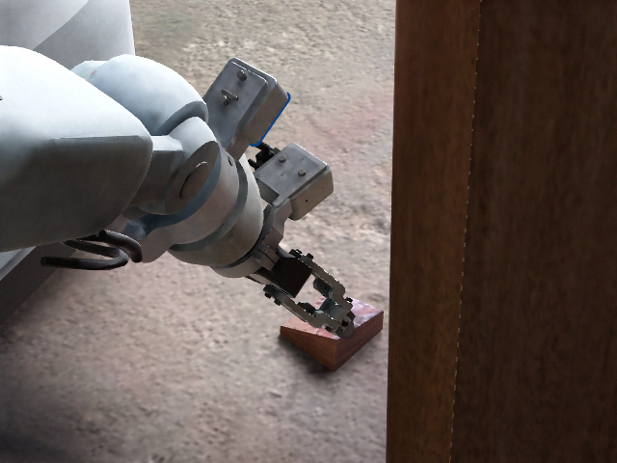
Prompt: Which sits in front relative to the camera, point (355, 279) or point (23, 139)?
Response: Point (23, 139)

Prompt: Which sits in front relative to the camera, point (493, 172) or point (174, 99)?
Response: Point (493, 172)

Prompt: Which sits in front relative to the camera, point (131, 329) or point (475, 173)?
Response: Point (475, 173)

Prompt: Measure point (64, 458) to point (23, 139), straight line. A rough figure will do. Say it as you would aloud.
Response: Forty-eight centimetres

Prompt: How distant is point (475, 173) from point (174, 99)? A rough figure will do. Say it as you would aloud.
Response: Thirty-six centimetres

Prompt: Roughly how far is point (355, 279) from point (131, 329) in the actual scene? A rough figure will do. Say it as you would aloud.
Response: Twenty centimetres

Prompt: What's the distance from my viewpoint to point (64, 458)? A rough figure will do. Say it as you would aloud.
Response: One hundred four centimetres

